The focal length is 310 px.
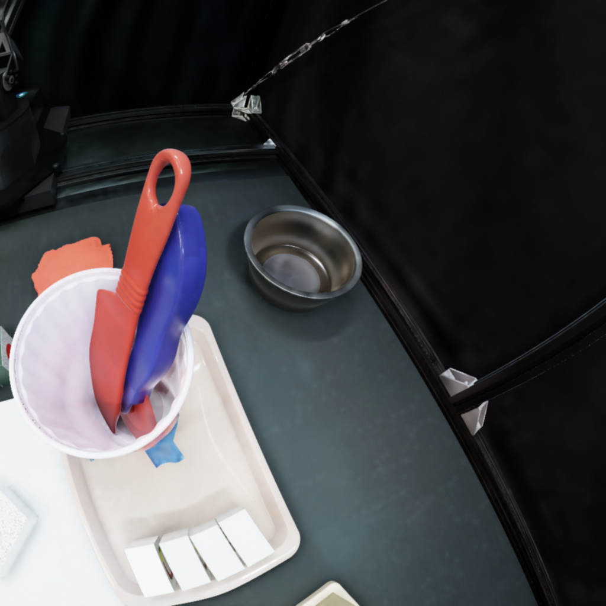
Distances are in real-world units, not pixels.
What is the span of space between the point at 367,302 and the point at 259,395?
0.167m

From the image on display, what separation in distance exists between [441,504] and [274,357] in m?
0.224

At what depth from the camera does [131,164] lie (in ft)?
1.104

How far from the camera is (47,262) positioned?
0.237 m

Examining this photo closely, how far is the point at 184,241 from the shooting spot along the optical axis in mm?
117

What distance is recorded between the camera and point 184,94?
44.4 cm

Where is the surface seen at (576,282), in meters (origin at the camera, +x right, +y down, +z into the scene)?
(0.216, -0.016, 0.179)

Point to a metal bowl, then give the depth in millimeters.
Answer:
(284, 254), 352 millimeters

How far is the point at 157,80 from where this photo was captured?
0.392 meters

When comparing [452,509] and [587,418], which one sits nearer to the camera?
[587,418]

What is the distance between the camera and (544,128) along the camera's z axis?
6.51 inches

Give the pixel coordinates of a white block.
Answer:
(172,544)

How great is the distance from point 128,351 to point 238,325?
14.2 centimetres

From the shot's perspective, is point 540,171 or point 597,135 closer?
point 597,135

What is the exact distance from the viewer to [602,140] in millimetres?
128

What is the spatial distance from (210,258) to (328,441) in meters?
0.215

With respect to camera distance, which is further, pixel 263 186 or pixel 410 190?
pixel 263 186

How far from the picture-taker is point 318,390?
275mm

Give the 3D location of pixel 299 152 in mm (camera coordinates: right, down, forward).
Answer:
(-6, -237, 452)
